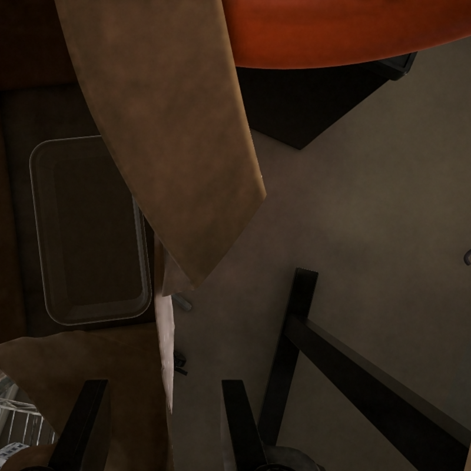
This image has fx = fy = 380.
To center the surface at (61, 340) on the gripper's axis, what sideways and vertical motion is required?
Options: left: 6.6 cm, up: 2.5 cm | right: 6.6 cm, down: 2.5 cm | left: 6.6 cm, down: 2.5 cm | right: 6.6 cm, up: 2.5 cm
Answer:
left: 6.6 cm, down: 2.5 cm
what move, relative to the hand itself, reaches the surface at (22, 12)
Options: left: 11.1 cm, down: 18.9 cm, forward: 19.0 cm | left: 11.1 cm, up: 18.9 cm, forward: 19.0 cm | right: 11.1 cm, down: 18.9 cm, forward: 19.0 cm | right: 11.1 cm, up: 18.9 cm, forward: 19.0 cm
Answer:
left: 11.1 cm, up: 18.9 cm, forward: 19.0 cm
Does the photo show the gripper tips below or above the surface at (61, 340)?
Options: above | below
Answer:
below
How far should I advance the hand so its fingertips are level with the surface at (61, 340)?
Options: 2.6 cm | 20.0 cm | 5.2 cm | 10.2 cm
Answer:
10.2 cm
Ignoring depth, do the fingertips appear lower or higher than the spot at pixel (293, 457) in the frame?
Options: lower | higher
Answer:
higher
